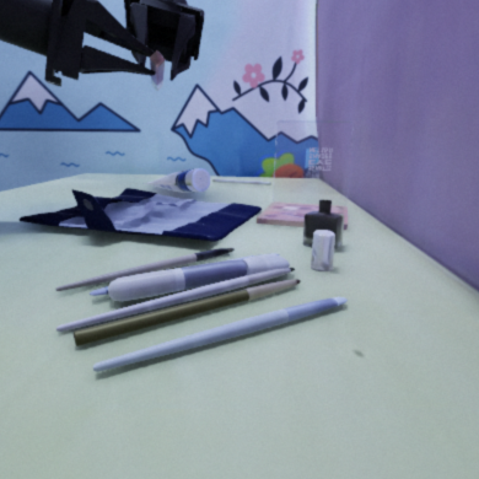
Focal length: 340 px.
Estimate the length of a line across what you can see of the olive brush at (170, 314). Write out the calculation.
Real size ≈ 13.9 cm
Endpoints: (75, 338), (299, 282)
Apparent size = √((299 - 75)² + (338 - 282)²) = 231 px
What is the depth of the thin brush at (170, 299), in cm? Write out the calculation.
Real size ≈ 15.6 cm
Endpoints: (56, 328), (294, 269)
Apparent size = √((294 - 56)² + (328 - 269)²) = 245 px
Distance = focal length · real size / apparent size = 340 · 15.6 / 245 = 21.6 cm
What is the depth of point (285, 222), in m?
0.40
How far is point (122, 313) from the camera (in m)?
0.19
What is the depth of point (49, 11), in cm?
30.8
